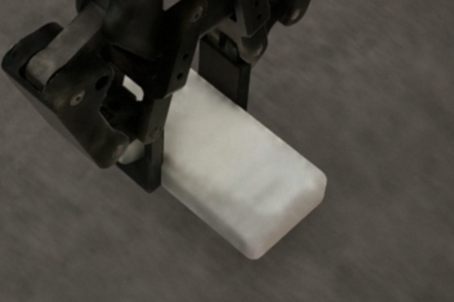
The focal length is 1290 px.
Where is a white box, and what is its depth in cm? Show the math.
Location: (230, 185)
Endpoints: (194, 212), (263, 125)
Size in the image = sqrt((263 - 194)**2 + (212 - 125)**2) = 111 px
Actual size ~ 4.3 cm
Distance from the camera = focal length * actual size / size in the image = 1290 * 4.3 / 111 = 50.0 cm
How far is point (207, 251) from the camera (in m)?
0.530
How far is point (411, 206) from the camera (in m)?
0.544
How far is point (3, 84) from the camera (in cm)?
57.8
